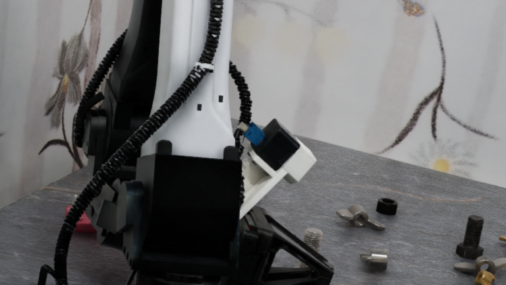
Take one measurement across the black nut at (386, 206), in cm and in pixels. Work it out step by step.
Real size ≈ 2.1 cm
Opposite edges: (376, 204), (396, 208)
Size in the image = sqrt((396 - 376)^2 + (208 - 204)^2) = 20 px
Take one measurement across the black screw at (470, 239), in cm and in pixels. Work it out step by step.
Real size ≈ 4.4 cm
Opposite edges: (467, 259), (476, 215)
Size in the image = sqrt((476 - 467)^2 + (259 - 215)^2) = 45 px
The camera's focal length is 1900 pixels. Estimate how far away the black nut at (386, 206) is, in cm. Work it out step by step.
Distance = focal length * real size / size in the image = 1900 * 2.1 / 20 = 199.5 cm
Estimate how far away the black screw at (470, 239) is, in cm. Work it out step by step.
Distance = focal length * real size / size in the image = 1900 * 4.4 / 45 = 185.8 cm
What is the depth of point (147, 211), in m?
1.419
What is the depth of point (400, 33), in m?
2.180
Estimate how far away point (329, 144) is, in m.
2.184
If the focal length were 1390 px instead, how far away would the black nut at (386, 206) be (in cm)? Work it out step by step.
Distance = focal length * real size / size in the image = 1390 * 2.1 / 20 = 145.9 cm
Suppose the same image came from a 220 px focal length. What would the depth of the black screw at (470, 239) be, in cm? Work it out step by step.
Distance = focal length * real size / size in the image = 220 * 4.4 / 45 = 21.5 cm
